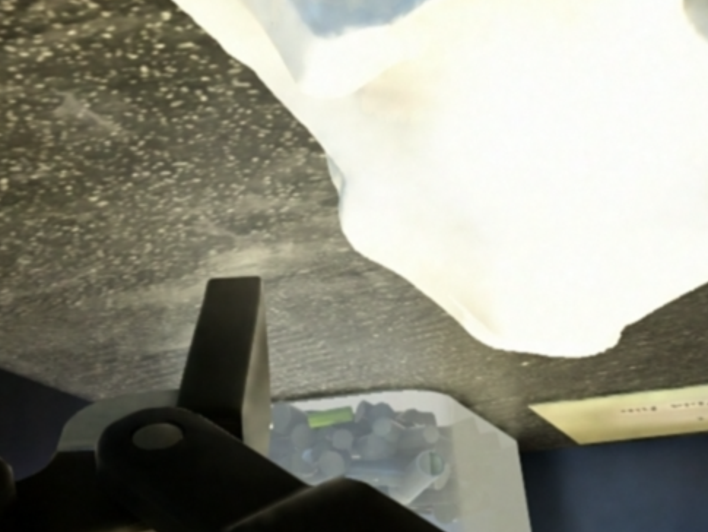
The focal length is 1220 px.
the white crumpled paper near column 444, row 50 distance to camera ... 0.202 m
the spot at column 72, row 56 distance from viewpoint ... 0.279 m
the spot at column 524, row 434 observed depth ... 0.738 m
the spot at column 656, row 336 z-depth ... 0.533 m
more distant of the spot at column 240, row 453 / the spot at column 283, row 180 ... the spot at column 283, row 180
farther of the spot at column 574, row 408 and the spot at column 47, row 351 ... the spot at column 574, row 408
